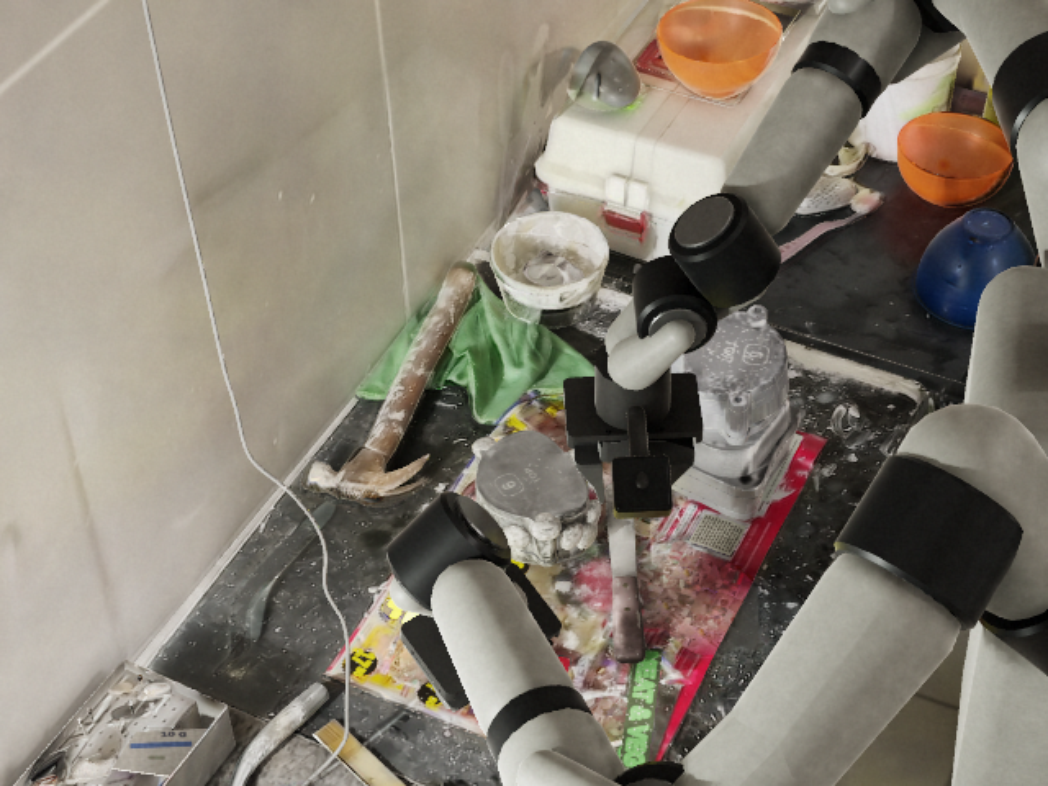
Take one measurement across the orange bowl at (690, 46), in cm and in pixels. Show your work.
True span ≈ 11.7 cm
Edges: (658, 49), (779, 49)
Apparent span = 779 − 658 = 121 px
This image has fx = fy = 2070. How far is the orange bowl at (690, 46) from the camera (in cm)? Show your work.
Depth = focal length × true span ÷ apparent span = 2070 × 11.7 ÷ 121 = 200.2 cm
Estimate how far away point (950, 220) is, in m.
2.155
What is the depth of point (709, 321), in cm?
147.4
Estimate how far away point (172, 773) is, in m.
1.575
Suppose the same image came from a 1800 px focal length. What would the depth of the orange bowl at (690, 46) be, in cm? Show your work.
Depth = focal length × true span ÷ apparent span = 1800 × 11.7 ÷ 121 = 174.0 cm
